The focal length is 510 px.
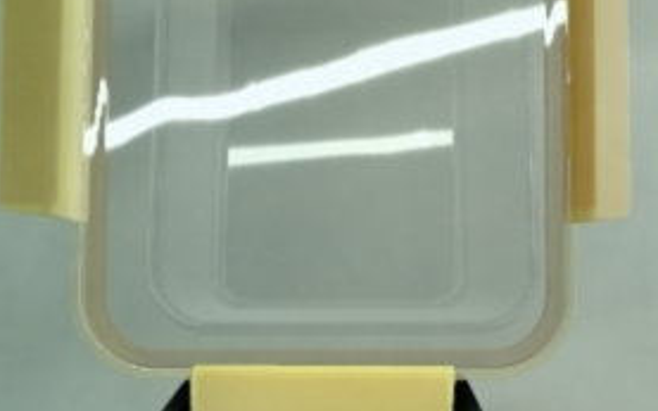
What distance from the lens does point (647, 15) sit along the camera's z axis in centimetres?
26.3

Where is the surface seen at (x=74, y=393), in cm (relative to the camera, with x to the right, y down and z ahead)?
(-10.9, 8.3, 22.2)

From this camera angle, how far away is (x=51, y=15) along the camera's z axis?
14.7 centimetres

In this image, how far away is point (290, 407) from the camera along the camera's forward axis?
12.2cm

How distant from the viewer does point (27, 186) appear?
143 mm

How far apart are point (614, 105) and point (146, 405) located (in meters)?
0.21

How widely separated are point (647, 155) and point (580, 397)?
0.402 feet

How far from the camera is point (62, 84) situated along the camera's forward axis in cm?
14.4

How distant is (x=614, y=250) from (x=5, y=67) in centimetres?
24.7

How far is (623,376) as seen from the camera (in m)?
0.22

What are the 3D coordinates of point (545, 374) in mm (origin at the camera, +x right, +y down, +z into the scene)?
(101, 79, 224)

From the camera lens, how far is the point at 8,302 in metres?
0.23

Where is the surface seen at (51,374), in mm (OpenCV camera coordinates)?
(-120, 75, 223)

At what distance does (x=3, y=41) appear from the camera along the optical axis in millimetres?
153

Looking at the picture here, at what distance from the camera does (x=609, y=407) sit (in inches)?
8.70
